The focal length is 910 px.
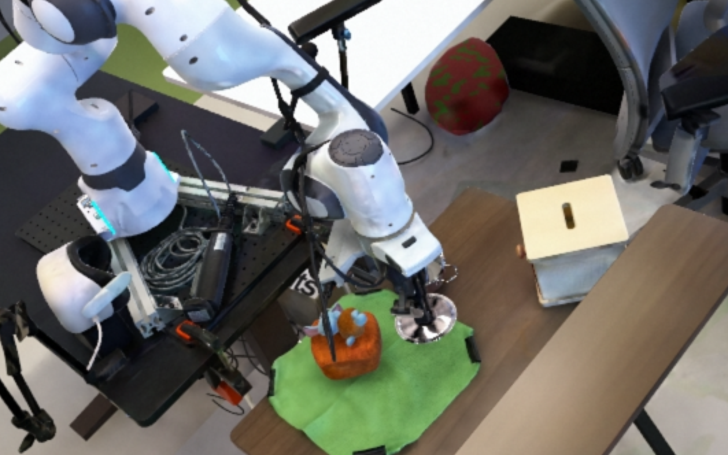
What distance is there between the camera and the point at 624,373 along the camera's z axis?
45.73 inches

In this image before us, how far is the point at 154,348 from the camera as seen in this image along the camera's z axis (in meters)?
1.508

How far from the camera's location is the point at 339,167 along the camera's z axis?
115.8cm

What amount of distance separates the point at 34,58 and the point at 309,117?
0.669 meters

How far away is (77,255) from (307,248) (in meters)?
0.383

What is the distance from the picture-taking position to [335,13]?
1.521m

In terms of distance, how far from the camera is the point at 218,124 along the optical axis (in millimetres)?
1926

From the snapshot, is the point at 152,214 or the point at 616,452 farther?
the point at 616,452

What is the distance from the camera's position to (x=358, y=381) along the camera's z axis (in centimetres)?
142.6

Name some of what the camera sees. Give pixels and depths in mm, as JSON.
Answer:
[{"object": "wooden box", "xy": [557, 243], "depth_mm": 1366}, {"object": "silver pot lid", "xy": [407, 330], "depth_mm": 1408}]

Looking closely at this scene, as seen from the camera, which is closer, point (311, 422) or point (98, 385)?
point (311, 422)

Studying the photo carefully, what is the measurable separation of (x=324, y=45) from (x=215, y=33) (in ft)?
3.322

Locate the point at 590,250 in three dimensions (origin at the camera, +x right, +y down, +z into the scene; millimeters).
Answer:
(331, 33, 1344)

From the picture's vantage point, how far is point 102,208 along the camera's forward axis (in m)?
1.603

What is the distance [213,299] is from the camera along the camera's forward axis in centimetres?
148.3

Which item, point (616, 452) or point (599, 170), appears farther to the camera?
point (599, 170)

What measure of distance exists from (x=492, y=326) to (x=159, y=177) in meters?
0.656

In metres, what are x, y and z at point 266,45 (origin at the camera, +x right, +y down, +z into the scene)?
(-0.127, -0.237, 1.185)
